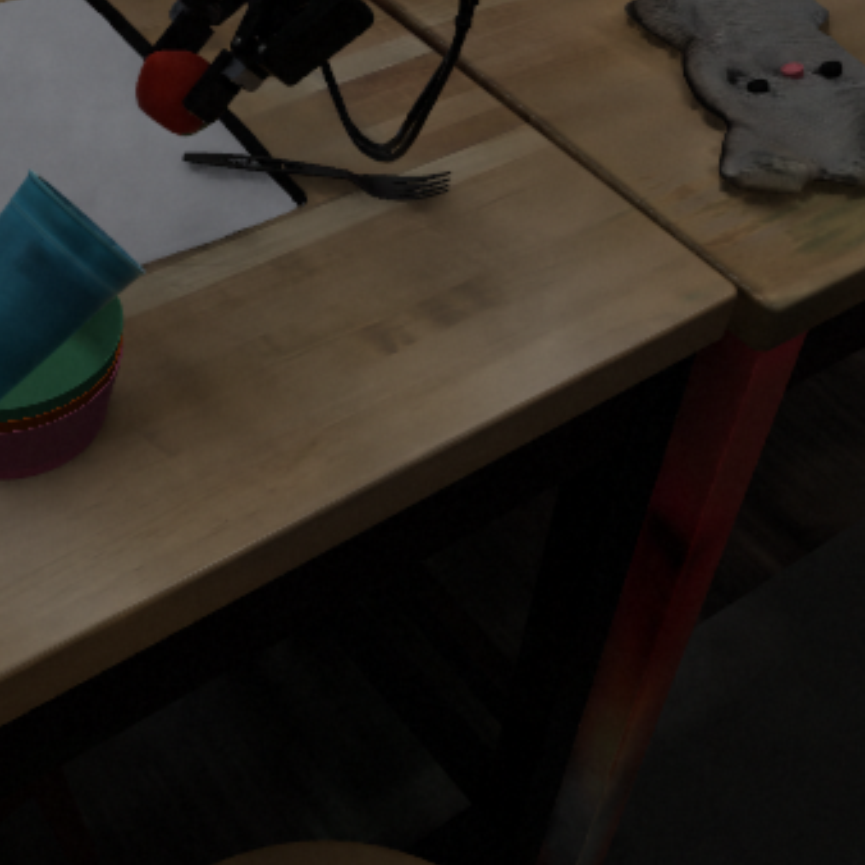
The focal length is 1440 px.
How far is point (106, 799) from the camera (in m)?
1.694
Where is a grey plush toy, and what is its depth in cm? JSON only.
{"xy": [825, 121], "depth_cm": 100.8}
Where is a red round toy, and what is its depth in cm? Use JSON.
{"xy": [165, 98], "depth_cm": 75.5}
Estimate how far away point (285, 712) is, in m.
1.795
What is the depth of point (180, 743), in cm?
175.3
